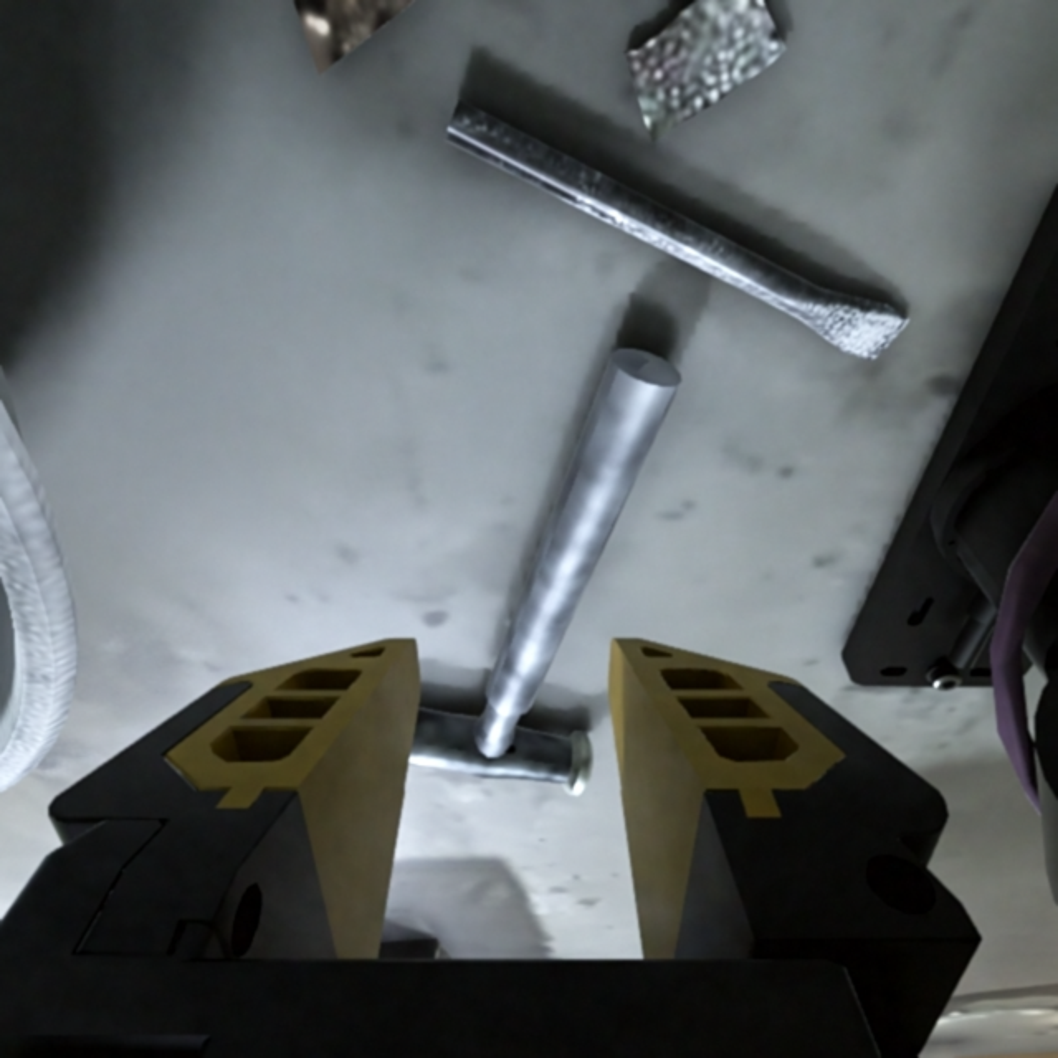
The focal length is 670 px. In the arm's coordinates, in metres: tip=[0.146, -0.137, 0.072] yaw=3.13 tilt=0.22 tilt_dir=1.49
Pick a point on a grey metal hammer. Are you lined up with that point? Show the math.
Grey metal hammer: pixel (595, 468)
Spot straight below the gripper: (524, 413)
Gap right in the picture: about 0.021 m
Gap up in the picture: about -0.006 m
Picture right, in the arm's axes = (cos(yaw), sin(yaw)) = (cos(3.13), sin(3.13)) = (-1.000, 0.012)
Picture up, in the arm's axes = (-sin(yaw), cos(yaw)) = (-0.012, -1.000)
Move = gap right * picture right + gap up * picture up = 0.021 * (-1.000, 0.012) + (-0.006) * (-0.012, -1.000) = (-0.021, 0.006) m
Goal = tip + move = (0.146, -0.137) + (-0.021, 0.006) = (0.125, -0.131) m
Length of the move = sqrt((-0.021)^2 + 0.006^2) = 0.022 m
Lined up (within 0.02 m)? 0.022 >= 0.02, so no
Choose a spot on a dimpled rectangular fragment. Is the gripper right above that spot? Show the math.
Dimpled rectangular fragment: pixel (716, 28)
Spot straight below the gripper: (524, 413)
Gap right in the picture: about 0.041 m
Gap up in the picture: about 0.097 m
Picture right, in the arm's axes = (cos(yaw), sin(yaw)) = (cos(3.13), sin(3.13)) = (-1.000, 0.012)
Picture up, in the arm's axes = (-sin(yaw), cos(yaw)) = (-0.012, -1.000)
Move = gap right * picture right + gap up * picture up = 0.041 * (-1.000, 0.012) + 0.097 * (-0.012, -1.000) = (-0.042, -0.097) m
Goal = tip + move = (0.146, -0.137) + (-0.042, -0.097) = (0.104, -0.234) m
Length of the move = sqrt((-0.042)^2 + (-0.097)^2) = 0.106 m
Lined up (within 0.02 m)? 0.106 >= 0.02, so no
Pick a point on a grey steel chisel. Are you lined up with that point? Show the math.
Grey steel chisel: pixel (832, 321)
Spot straight below the gripper: (524, 413)
Gap right in the picture: about 0.083 m
Gap up in the picture: about 0.035 m
Picture right, in the arm's axes = (cos(yaw), sin(yaw)) = (cos(3.13), sin(3.13)) = (-1.000, 0.012)
Picture up, in the arm's axes = (-sin(yaw), cos(yaw)) = (-0.012, -1.000)
Move = gap right * picture right + gap up * picture up = 0.083 * (-1.000, 0.012) + 0.035 * (-0.012, -1.000) = (-0.083, -0.034) m
Goal = tip + move = (0.146, -0.137) + (-0.083, -0.034) = (0.063, -0.171) m
Length of the move = sqrt((-0.083)^2 + (-0.034)^2) = 0.090 m
Lined up (within 0.02 m)? 0.090 >= 0.02, so no
